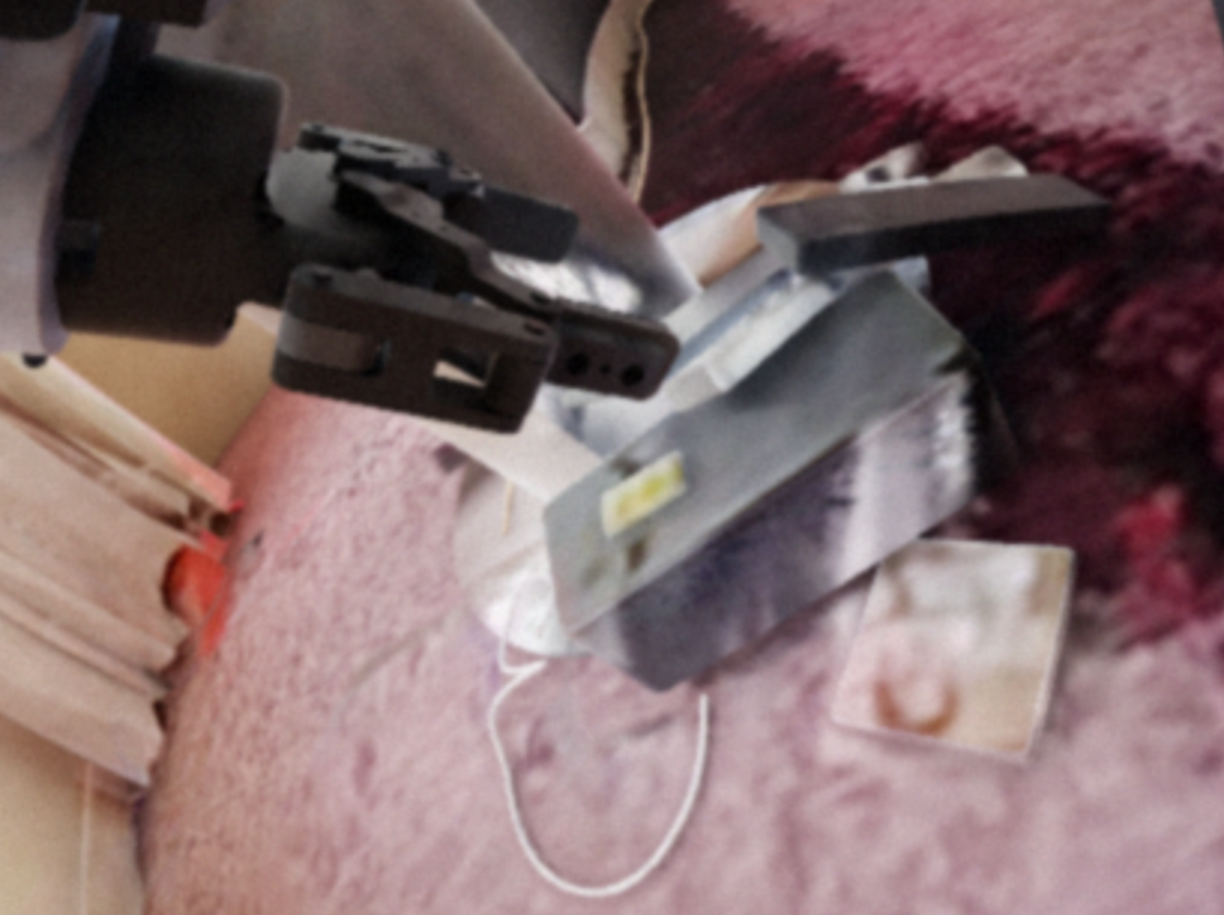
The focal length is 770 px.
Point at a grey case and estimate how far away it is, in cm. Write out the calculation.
Position in the image: (674, 602)
Opposite edges: (561, 627), (975, 352)
Size in pixels = sqrt((975 - 561)**2 + (627 - 352)**2) = 497 px
Physical size ~ 19.3 cm
Distance from the camera = focal length * physical size / size in pixels = 770 * 19.3 / 497 = 29.9 cm
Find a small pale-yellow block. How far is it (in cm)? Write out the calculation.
Position in the image: (638, 494)
Opposite edges: (603, 519), (687, 468)
Size in pixels = sqrt((687 - 603)**2 + (519 - 468)**2) = 98 px
Physical size ~ 4.2 cm
Distance from the camera = focal length * physical size / size in pixels = 770 * 4.2 / 98 = 33.0 cm
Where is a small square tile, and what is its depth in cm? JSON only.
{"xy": [998, 608], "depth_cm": 28.1}
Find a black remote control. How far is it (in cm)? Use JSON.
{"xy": [980, 225], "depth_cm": 31.8}
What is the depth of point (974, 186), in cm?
34.3
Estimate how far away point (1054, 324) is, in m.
0.341
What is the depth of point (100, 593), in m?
0.866
